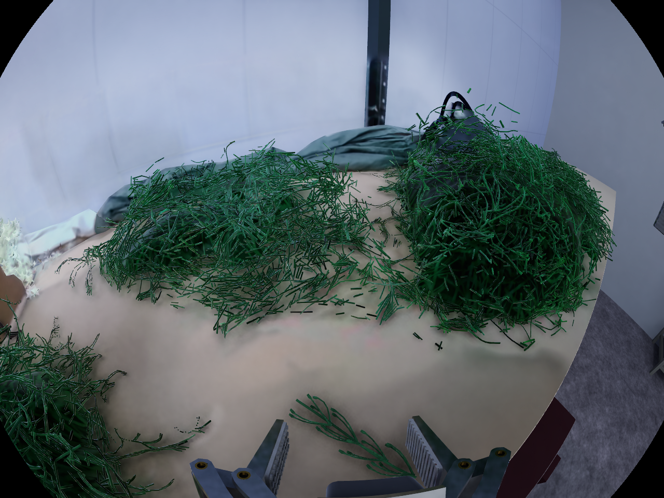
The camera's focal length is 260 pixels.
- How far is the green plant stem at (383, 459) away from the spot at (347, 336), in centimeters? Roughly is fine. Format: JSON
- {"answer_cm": 13}
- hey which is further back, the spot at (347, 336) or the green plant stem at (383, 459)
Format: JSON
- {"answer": "spot at (347, 336)"}
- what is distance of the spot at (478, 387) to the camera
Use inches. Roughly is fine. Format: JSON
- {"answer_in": 8}
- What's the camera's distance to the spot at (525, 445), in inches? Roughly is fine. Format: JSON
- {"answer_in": 12}
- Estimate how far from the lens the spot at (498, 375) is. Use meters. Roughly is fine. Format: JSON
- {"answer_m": 0.20}
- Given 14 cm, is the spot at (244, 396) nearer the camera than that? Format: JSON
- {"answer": false}
